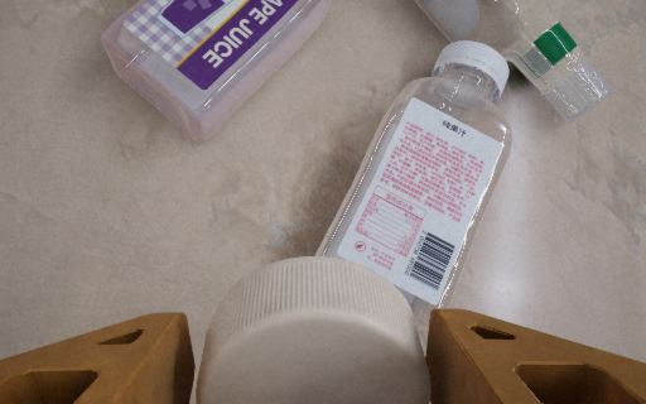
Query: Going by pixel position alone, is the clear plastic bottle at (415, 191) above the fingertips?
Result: Yes.
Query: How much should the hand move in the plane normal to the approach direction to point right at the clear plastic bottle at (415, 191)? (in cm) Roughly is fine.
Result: It's 5 centimeters to the right and 6 centimeters down.
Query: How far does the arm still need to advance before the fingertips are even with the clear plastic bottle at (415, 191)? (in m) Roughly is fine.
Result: 0.16 meters along the approach axis.
